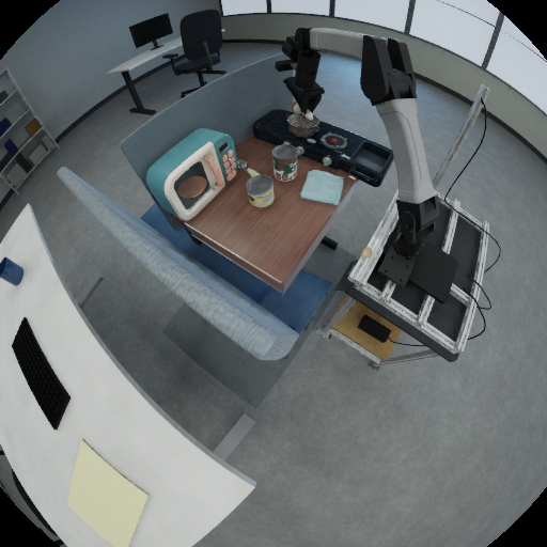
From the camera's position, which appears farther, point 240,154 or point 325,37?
point 240,154

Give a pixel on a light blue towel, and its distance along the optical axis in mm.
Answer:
(329, 188), 602 mm

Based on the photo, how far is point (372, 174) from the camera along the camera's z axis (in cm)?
58.2

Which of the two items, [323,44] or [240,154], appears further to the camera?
[240,154]

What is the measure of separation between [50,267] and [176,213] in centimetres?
50.6

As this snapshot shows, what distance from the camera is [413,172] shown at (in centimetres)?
35.3

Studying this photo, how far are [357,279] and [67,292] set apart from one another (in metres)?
0.777

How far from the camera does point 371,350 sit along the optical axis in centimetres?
91.9

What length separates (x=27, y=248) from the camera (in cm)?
59.1

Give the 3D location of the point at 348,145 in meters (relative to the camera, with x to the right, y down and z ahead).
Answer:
(0.227, -0.385, 0.626)

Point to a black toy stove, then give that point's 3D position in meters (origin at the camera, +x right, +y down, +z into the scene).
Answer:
(362,158), at (0.276, -0.355, 0.645)

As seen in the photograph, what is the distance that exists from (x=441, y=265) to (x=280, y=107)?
2.621ft

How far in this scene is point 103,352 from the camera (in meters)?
0.432

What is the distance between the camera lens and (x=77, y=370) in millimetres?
412

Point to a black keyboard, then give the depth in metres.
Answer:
(32, 358), 0.401 metres

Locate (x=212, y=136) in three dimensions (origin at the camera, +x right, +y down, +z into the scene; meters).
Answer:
(-0.150, -0.336, 0.505)

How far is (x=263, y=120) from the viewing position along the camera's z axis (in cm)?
70.6

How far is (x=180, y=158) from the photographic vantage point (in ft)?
1.563

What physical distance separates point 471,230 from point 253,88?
0.847 metres

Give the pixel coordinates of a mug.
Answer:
(12, 270)

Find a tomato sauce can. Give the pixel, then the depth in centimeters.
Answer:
(281,155), 57.2 centimeters

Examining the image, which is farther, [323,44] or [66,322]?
[66,322]
